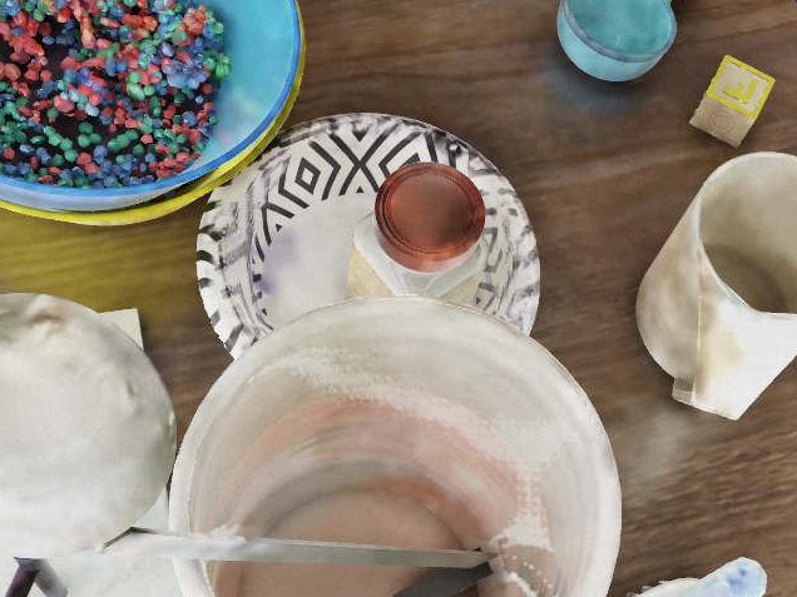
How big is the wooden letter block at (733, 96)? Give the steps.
True size ~ 4.1 cm
Edges: (714, 136), (749, 66)
Apparent size = sqrt((749 - 714)**2 + (136 - 66)**2) = 78 px
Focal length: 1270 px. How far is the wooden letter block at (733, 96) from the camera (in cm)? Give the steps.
Depth = focal length * true size / apparent size = 1270 * 4.1 / 78 = 66.8 cm
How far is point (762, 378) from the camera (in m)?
0.530
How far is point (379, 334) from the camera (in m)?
0.403
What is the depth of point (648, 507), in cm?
58.5
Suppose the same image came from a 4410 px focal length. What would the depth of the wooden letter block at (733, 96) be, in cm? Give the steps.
Depth = focal length * true size / apparent size = 4410 * 4.1 / 78 = 231.8 cm
